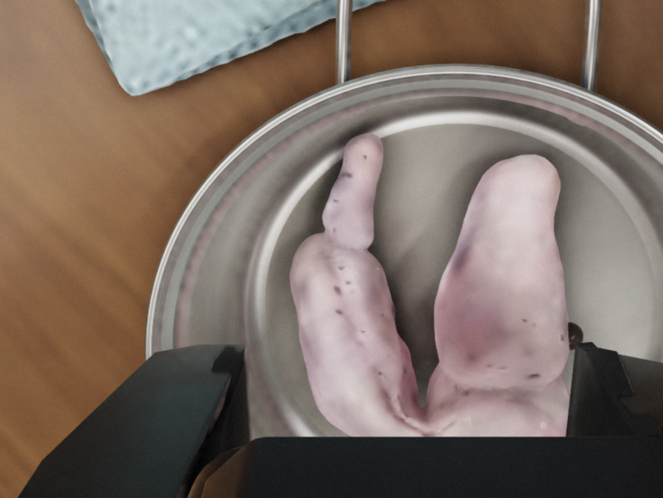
<question>How far away from the fingertips is the pink toy animal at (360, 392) (cm)?</question>
<answer>About 5.2 cm</answer>
<question>What two moves in the plane at right angles to the fingers would put the TCP in line with the spot at (481, 20) (cm)?</question>
<answer>Right: 1.5 cm and up: 3.9 cm</answer>
<question>Report the distance the spot at (483, 130) lies ahead of the fingertips along the gripper's heading. [cm]</question>
<answer>About 6.7 cm</answer>
